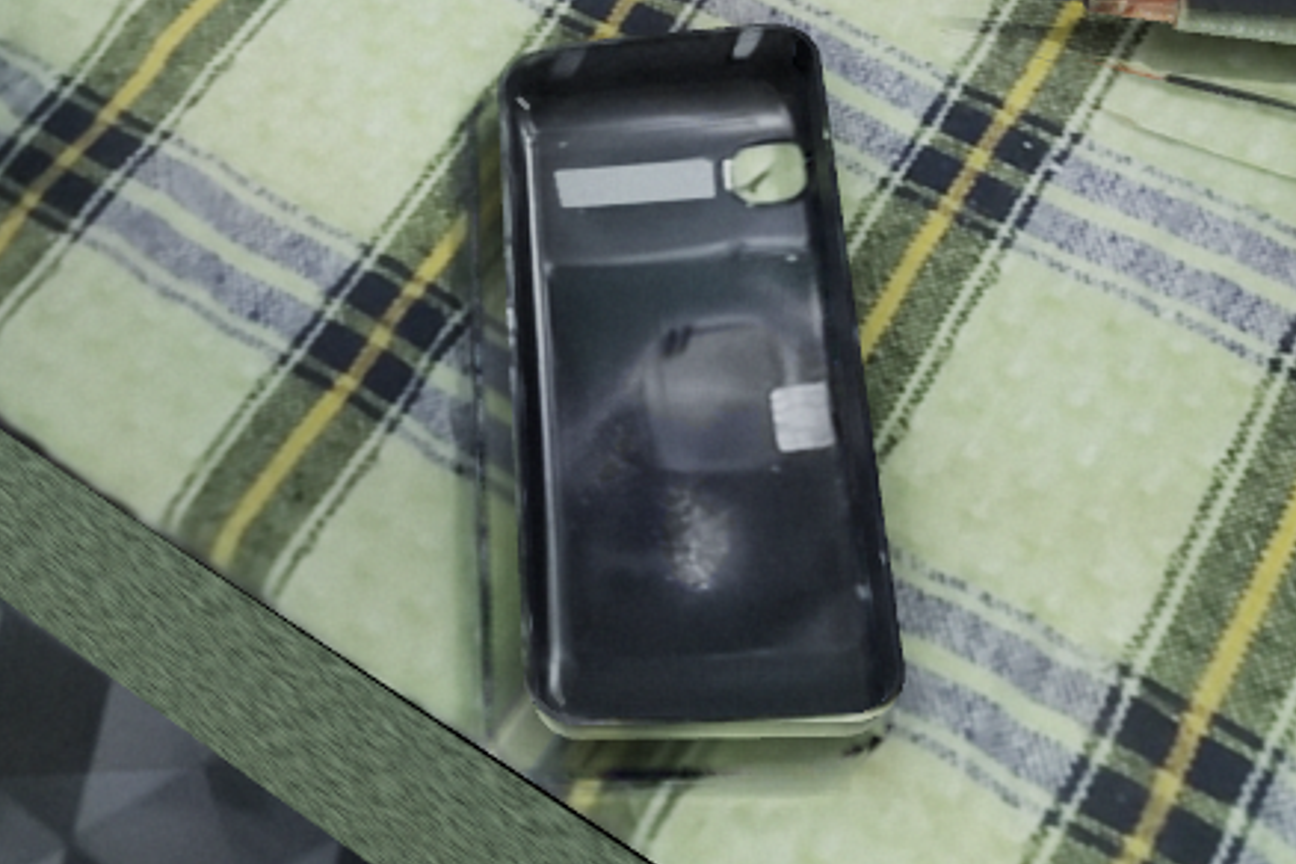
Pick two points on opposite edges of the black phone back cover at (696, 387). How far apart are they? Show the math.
True size ≈ 5.5 cm
Endpoints: (512, 403), (863, 374)
Size in pixels = sqrt((863 - 512)^2 + (403 - 374)^2) = 352 px
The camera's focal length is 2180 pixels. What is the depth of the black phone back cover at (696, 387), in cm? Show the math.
Distance = focal length * true size / size in pixels = 2180 * 5.5 / 352 = 34.1 cm
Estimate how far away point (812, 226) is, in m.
0.361
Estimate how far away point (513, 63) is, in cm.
38.0
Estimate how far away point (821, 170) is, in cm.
36.4
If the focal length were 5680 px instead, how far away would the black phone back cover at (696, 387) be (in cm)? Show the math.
Distance = focal length * true size / size in pixels = 5680 * 5.5 / 352 = 88.8 cm
